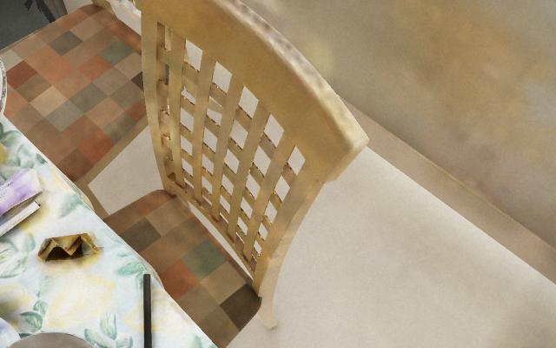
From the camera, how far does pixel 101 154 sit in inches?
45.71

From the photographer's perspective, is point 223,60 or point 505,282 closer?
point 223,60

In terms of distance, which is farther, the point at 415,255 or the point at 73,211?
the point at 415,255

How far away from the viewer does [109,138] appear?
116.6 cm

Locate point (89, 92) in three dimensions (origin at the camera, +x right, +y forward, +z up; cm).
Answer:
(-46.2, 120.8, 19.9)

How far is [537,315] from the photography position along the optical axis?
4.584 feet

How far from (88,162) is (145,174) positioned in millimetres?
462

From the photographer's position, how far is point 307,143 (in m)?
0.606

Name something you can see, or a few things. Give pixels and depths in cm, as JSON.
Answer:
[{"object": "long thin rod", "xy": [148, 303], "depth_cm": 62.8}, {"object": "chair", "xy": [159, 243], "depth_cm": 99.8}]

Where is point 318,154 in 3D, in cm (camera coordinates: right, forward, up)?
(4.8, 59.1, 2.3)

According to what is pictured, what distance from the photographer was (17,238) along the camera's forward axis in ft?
2.233

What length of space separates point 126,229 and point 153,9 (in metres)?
0.476

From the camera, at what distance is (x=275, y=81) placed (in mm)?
627

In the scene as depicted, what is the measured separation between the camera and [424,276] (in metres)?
1.448

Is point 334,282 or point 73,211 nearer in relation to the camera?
point 73,211

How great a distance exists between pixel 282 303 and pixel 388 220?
41.9 cm

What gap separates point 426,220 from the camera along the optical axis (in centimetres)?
153.6

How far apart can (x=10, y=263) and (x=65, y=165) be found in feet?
1.617
